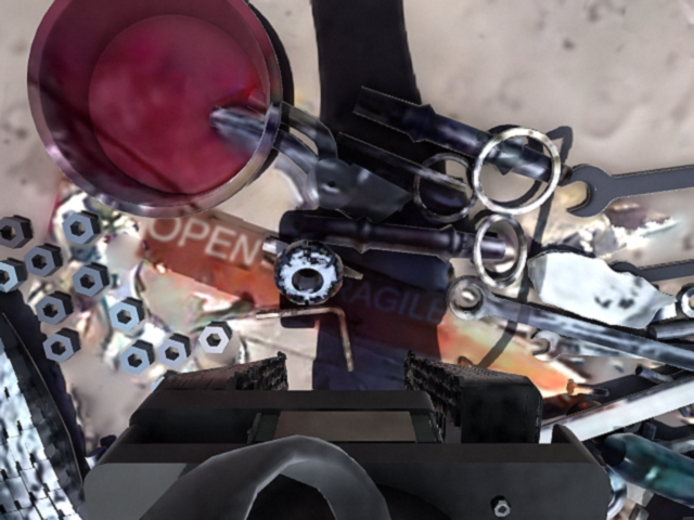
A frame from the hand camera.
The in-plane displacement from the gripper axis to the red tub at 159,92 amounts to 10.6 centimetres left and 12.7 centimetres up.
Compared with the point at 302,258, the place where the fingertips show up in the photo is lower.
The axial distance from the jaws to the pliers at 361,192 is 7.6 centimetres.
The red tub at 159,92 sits 18.6 centimetres from the gripper's fingertips.
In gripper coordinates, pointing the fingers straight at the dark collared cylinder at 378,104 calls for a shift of 1.7 centimetres right and 11.9 centimetres up.
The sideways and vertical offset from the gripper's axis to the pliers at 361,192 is 0.8 centimetres right and 7.2 centimetres up.
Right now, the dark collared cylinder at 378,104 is 14.1 centimetres from the gripper tips.
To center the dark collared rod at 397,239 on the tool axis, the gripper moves 2.8 centimetres right and 4.6 centimetres up.
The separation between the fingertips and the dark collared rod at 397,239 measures 8.6 centimetres.
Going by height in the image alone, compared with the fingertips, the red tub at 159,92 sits higher.
